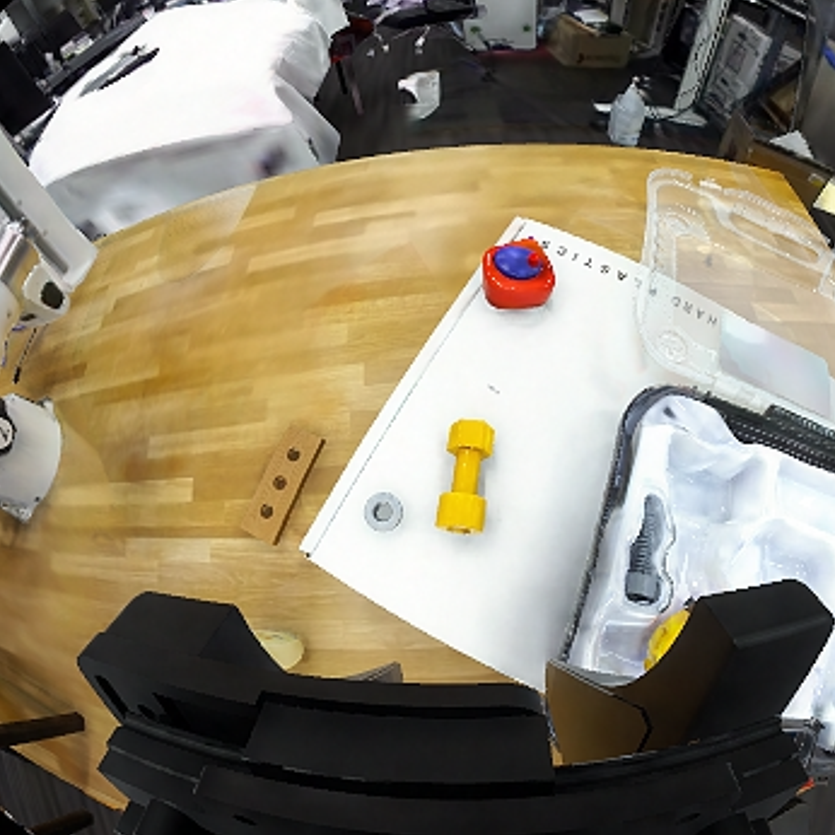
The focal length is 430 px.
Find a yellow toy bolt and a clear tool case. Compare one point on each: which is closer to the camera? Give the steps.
Yellow toy bolt: pixel (479, 438), depth ≈ 25.9 cm
Clear tool case: pixel (713, 266), depth ≈ 33.1 cm
Comparison: 25.9 < 33.1
Closer to the camera: yellow toy bolt
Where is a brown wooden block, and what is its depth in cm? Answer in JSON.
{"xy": [266, 488], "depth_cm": 38.3}
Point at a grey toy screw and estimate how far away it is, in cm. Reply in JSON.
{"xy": [643, 580], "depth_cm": 19.5}
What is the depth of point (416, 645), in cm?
34.5
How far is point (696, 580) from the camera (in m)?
0.22
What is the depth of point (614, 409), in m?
0.29
